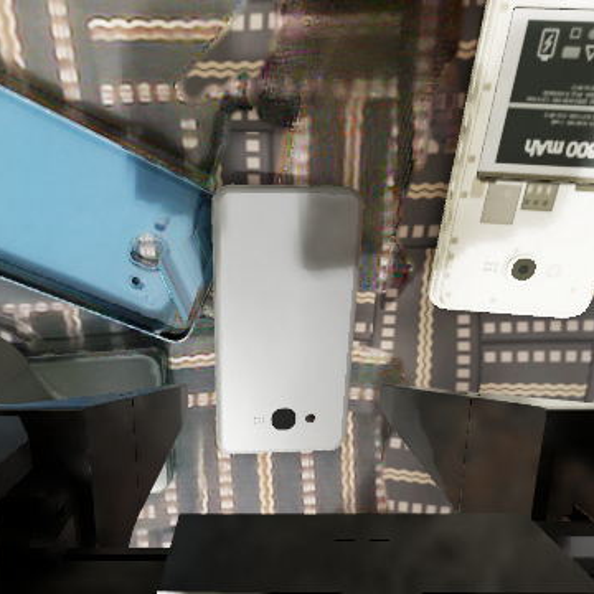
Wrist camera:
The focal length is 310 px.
Looking at the grey back cover, how wide is it, in cm? No need to be exact.
7
Okay, and how long is the grey back cover, in cm? No need to be exact.
14
What is the distance between the camera and the grey back cover, in cm? No need to be exact.
16
